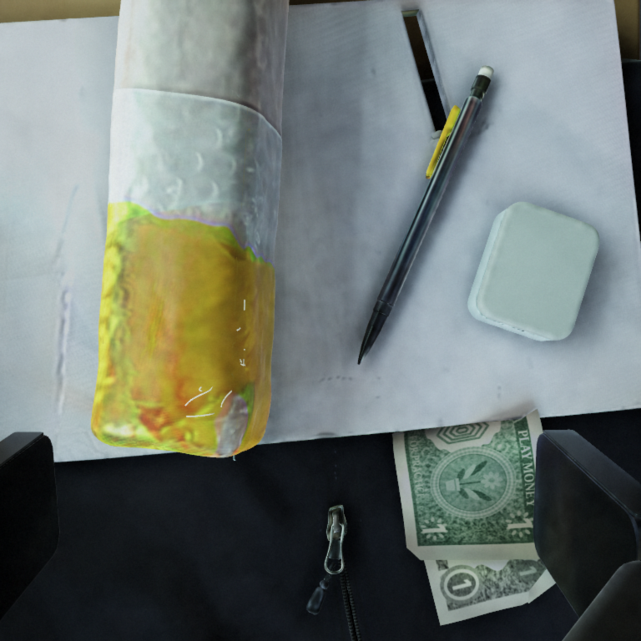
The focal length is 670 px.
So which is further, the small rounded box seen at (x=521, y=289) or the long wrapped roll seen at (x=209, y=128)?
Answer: The small rounded box.
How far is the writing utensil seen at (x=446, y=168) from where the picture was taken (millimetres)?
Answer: 297 millimetres.
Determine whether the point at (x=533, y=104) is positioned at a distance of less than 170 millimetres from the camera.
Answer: No.
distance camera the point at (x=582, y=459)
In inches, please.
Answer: 3.9 inches.
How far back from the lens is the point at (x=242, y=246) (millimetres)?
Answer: 242 millimetres.
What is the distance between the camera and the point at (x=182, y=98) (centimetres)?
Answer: 23.8 centimetres.
